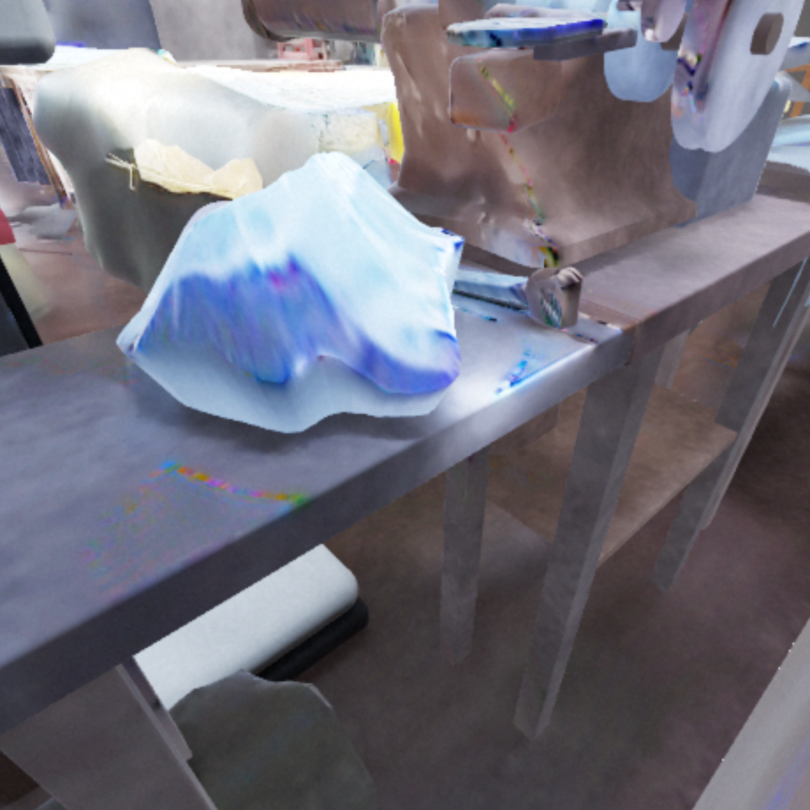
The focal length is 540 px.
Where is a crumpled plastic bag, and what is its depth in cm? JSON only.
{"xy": [356, 277], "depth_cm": 28.7}
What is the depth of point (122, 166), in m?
1.42
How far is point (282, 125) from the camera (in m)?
1.07
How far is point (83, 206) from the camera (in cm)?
164.6
